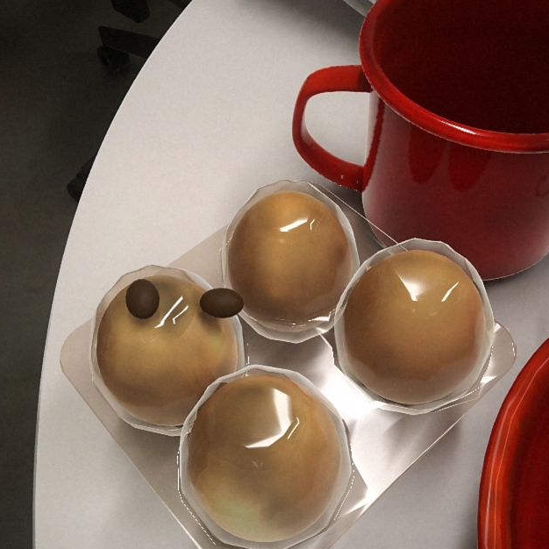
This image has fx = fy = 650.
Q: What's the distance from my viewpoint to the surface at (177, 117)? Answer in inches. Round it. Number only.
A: 12
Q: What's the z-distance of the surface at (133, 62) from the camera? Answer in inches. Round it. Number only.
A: 59
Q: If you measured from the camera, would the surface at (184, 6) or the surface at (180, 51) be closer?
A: surface at (180, 51)
